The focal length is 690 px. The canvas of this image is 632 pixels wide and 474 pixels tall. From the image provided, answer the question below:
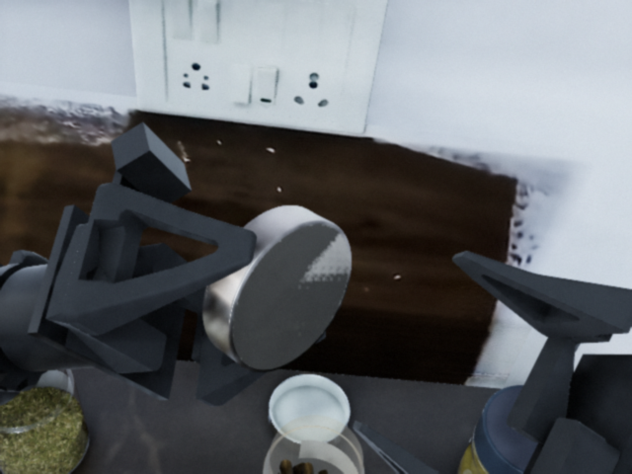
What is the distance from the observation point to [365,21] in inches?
23.79

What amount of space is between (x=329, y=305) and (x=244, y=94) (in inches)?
14.57

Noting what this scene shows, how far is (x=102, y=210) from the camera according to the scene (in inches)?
12.02

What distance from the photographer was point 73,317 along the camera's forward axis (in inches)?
11.16

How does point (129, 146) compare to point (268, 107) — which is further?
point (268, 107)

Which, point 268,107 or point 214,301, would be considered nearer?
point 214,301

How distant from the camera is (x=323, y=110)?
2.195 feet

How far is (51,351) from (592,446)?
25.5 cm

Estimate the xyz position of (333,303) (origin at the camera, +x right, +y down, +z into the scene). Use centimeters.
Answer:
(0.8, 3.3, 34.0)

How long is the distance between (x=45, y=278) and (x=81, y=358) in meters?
0.043

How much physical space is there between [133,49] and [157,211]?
0.380m

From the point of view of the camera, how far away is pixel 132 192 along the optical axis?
0.310 meters

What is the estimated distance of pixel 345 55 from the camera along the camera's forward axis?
0.628 m

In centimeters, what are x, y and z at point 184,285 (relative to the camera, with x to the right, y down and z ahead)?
(-5.4, 2.0, 28.6)

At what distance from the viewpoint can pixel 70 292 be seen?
287 mm

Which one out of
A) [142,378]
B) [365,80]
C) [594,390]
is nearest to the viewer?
[594,390]

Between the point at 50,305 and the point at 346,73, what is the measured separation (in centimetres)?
41.8

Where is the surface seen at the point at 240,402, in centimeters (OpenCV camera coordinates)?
(-7.4, 16.2, 68.0)

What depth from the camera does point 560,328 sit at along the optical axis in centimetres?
34.0

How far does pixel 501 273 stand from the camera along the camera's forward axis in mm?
313

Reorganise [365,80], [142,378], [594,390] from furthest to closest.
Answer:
1. [365,80]
2. [142,378]
3. [594,390]

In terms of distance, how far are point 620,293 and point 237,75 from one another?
0.437 metres

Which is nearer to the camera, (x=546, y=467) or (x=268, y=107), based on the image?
(x=546, y=467)
